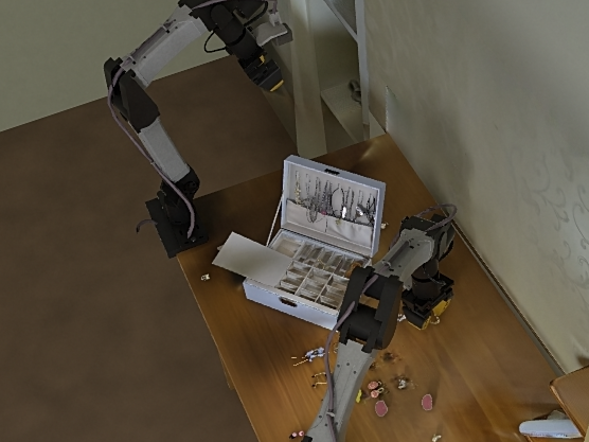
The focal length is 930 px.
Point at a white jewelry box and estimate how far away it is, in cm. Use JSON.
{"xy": [278, 268], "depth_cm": 202.3}
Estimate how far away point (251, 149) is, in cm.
343.0
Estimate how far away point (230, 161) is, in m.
3.399
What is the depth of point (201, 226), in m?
2.167
